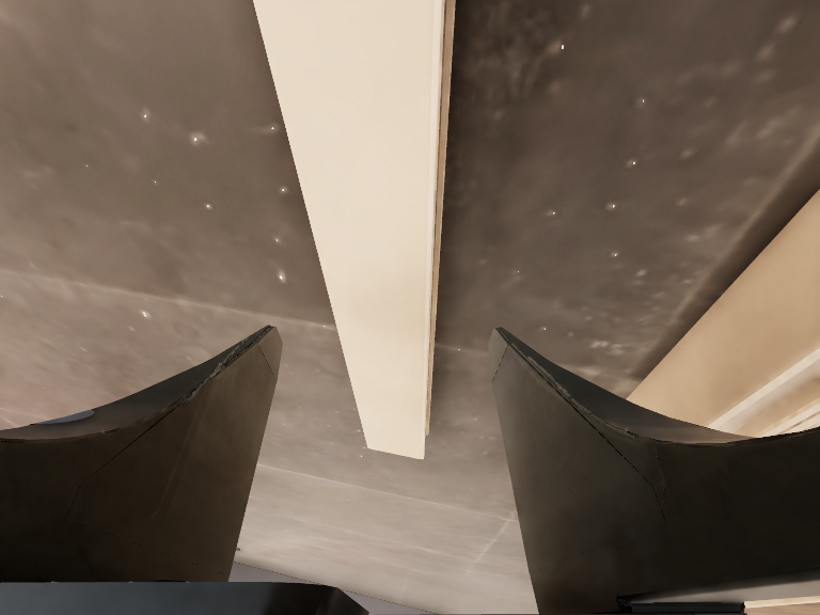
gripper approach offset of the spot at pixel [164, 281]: 54 mm
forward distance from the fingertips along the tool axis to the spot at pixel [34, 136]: 56 mm
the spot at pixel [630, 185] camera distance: 121 mm
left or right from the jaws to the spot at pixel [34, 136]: left
